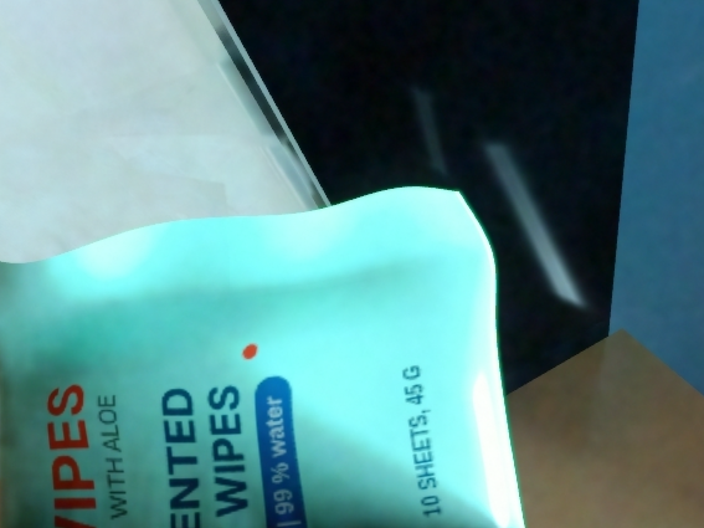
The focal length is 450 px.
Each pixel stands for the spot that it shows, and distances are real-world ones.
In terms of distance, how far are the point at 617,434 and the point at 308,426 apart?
39.89 inches

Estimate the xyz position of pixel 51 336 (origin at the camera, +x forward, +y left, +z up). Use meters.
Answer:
(0.062, 0.046, -0.011)

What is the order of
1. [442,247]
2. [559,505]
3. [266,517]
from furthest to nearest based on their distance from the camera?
[559,505] → [442,247] → [266,517]

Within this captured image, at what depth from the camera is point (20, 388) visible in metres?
0.058

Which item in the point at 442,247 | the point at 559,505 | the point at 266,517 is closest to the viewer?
the point at 266,517

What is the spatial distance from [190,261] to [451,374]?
42 mm

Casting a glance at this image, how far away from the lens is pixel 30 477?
0.176ft

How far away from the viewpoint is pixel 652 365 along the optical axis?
3.127 feet

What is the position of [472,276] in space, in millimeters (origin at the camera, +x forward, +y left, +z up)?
(73, -18, -2)

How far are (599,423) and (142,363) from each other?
3.388 ft

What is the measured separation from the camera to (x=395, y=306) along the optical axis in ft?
0.222

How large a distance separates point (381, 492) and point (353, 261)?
33 millimetres

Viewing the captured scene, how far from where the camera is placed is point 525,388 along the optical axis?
39.74 inches

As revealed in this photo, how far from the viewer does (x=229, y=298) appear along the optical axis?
6.6 centimetres

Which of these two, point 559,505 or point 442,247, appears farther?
point 559,505

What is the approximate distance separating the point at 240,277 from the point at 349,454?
30 millimetres

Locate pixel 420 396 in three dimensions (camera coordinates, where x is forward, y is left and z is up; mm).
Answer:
(62, -9, -18)

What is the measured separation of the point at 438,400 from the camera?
0.204 feet

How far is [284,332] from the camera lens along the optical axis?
0.062m

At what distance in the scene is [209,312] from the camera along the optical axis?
6.4 centimetres

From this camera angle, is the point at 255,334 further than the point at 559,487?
No
